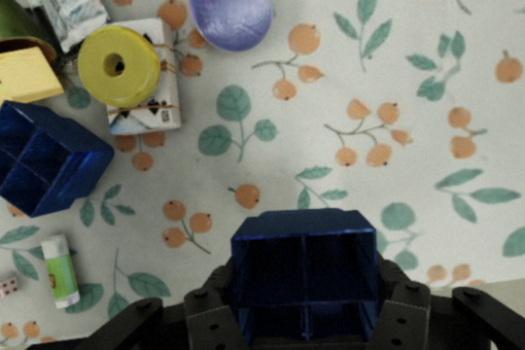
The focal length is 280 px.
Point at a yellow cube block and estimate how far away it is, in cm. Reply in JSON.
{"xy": [32, 69], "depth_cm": 22.3}
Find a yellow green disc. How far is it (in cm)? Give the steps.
Position in the image: (111, 52)
Edges: (77, 66), (160, 66)
Apparent span = 160 − 77 = 83 px
True span ≈ 6.4 cm
Distance = focal length × true span / apparent span = 280 × 6.4 / 83 = 21.6 cm
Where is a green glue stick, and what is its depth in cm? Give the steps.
Position in the image: (60, 270)
Edges: (57, 257), (68, 305)
Apparent span = √((68 − 57)² + (305 − 257)²) = 49 px
True span ≈ 4.8 cm
Distance = focal length × true span / apparent span = 280 × 4.8 / 49 = 27.4 cm
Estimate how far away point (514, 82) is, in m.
0.25
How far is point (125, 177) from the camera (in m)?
0.27
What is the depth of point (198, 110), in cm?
25.9
